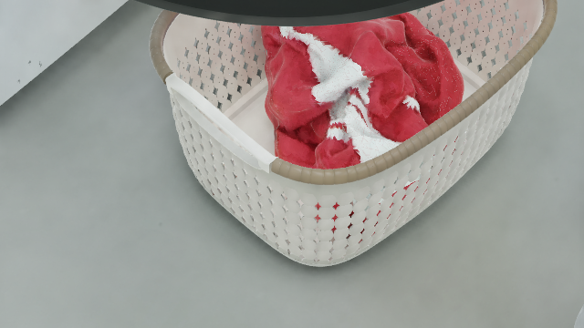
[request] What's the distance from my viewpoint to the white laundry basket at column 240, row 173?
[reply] ~1.24 m.
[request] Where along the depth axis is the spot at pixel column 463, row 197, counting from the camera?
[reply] ~1.35 m.
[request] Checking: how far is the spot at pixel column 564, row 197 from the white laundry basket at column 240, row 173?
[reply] ~0.29 m.
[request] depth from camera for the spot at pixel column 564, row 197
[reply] ~1.35 m.
